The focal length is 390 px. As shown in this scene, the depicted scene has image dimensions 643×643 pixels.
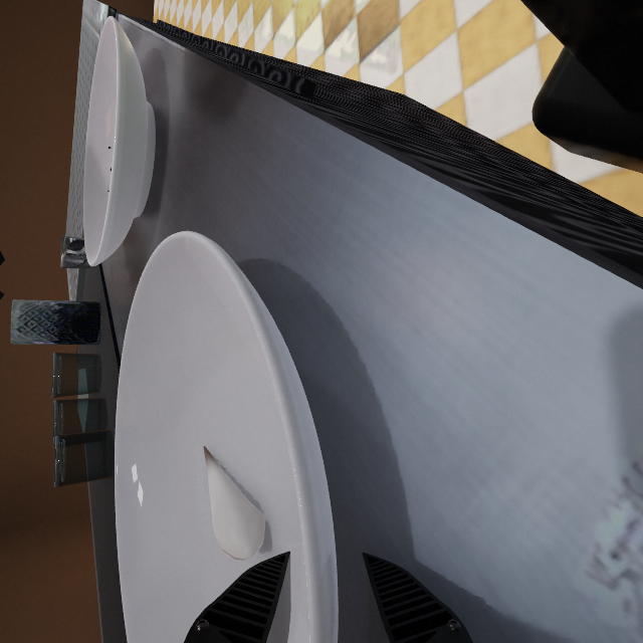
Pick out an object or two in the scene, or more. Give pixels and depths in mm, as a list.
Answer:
- clear glass [75, 367]: 750 mm
- tumbler [94, 447]: 627 mm

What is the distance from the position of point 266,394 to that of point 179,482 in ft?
0.559

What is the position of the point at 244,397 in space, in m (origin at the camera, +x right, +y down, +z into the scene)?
(-0.048, 0.047, 0.241)

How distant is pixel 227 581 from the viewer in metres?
0.253

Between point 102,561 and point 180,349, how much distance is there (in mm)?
620

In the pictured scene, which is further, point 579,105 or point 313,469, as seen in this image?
point 579,105

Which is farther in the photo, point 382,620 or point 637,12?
point 637,12

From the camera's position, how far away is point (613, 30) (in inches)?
14.74

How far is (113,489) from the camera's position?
63.5 centimetres

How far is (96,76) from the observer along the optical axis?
58.6 centimetres

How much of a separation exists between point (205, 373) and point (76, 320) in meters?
0.614

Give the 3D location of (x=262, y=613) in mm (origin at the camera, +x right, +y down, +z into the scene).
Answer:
(-18, 89, 119)

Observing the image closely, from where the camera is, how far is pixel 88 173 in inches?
25.64

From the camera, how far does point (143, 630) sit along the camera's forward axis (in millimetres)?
292

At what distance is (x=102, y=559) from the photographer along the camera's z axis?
69.4 centimetres

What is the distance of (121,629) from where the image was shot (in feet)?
1.816

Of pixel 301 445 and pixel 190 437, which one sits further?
pixel 190 437

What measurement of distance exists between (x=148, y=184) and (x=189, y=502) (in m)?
0.400
